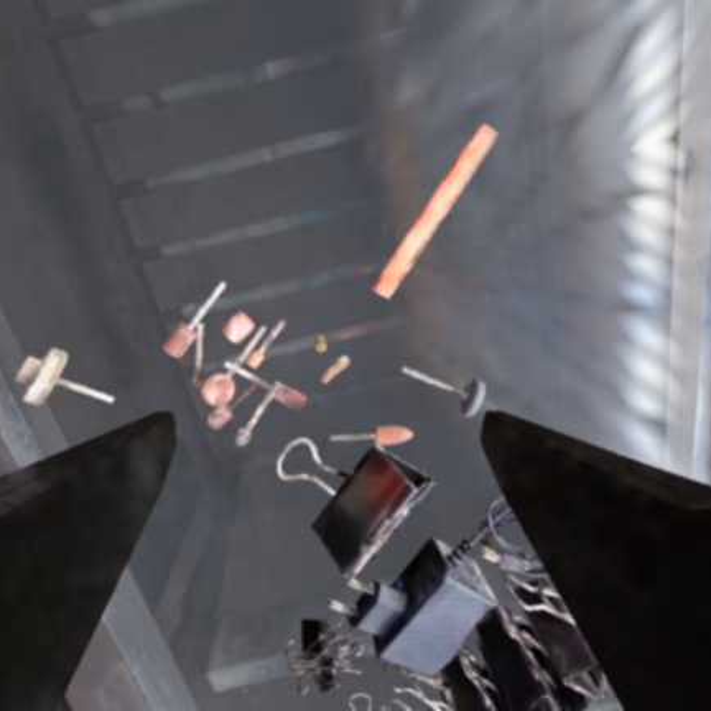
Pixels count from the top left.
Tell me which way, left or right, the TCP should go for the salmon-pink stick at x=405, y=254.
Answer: right
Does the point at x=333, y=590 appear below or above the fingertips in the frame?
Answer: below
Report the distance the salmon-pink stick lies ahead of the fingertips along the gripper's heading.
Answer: approx. 8.0 centimeters
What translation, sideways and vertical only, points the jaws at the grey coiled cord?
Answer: 9.2 centimeters to the right / 10.2 centimeters down
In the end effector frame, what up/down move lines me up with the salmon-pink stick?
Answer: 4.2 centimeters up
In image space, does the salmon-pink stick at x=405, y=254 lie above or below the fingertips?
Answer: above
